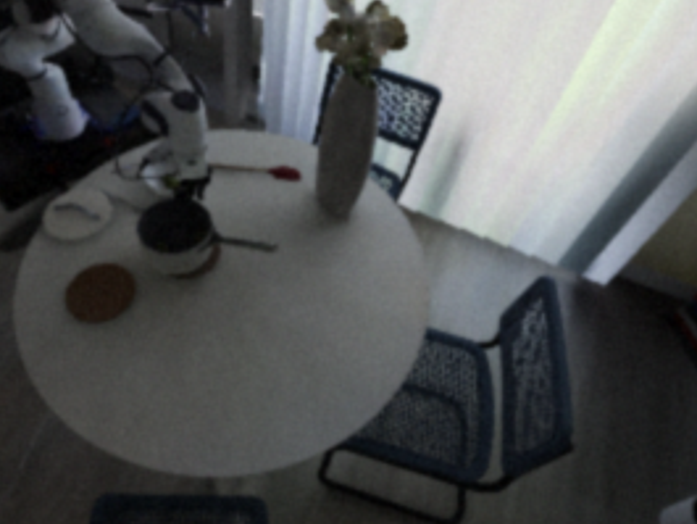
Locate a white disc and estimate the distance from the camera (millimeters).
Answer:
(59, 222), 1347 millimeters

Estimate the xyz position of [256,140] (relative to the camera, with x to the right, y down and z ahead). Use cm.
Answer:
(-33.2, -42.6, 169.7)

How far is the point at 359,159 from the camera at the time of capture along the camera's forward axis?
1.335 meters

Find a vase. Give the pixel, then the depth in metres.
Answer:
(353, 119), 1.252 metres

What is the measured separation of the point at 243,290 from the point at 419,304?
1.536 ft

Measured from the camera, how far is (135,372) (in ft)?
3.768

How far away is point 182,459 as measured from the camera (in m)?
1.065

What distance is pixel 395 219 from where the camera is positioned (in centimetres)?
157.1

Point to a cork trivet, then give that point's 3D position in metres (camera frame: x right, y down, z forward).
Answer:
(101, 296), at (-0.653, 0.093, 1.236)

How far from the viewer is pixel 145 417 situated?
109.7cm

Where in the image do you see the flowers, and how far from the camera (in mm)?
(382, 27), 1042 mm

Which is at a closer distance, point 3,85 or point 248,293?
point 248,293

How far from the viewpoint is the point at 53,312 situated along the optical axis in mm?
1195

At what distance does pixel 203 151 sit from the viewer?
3.798 ft

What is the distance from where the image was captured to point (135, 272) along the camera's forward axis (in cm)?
130.5

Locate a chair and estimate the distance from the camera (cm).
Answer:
(477,470), 149.8 cm

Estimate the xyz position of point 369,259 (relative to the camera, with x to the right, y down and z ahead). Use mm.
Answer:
(45, -12, 1464)

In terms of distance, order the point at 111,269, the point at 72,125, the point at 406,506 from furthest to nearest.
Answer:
the point at 406,506
the point at 72,125
the point at 111,269

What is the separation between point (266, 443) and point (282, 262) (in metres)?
0.487

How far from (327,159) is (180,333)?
61.6cm

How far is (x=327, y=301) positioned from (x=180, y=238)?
454mm

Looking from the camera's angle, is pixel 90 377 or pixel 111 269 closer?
pixel 90 377
